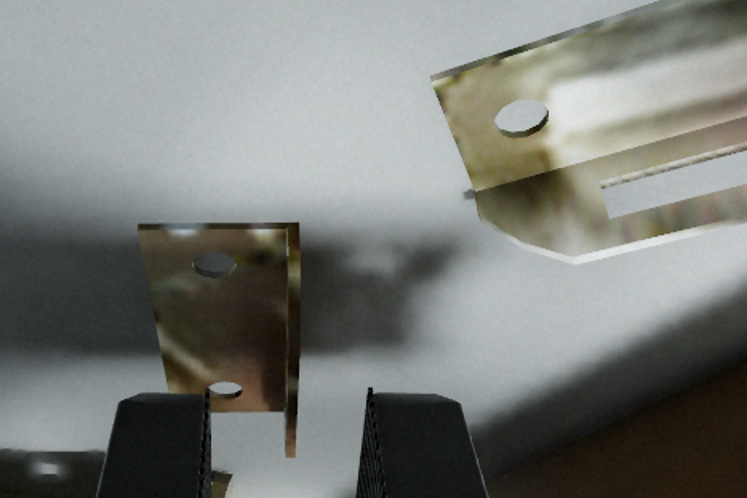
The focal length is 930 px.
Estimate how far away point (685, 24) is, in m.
0.074
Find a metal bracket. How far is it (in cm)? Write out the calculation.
Location: (679, 85)
Edge pixels: (603, 19), (676, 240)
Apparent size = √((676 − 603)² + (240 − 19)²) = 233 px
Physical size ≈ 2.0 cm
Depth = focal length × physical size / apparent size = 930 × 2.0 / 233 = 8.0 cm
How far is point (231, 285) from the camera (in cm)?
10.3
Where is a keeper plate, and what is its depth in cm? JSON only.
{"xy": [243, 338], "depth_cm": 11.2}
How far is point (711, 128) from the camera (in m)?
0.083
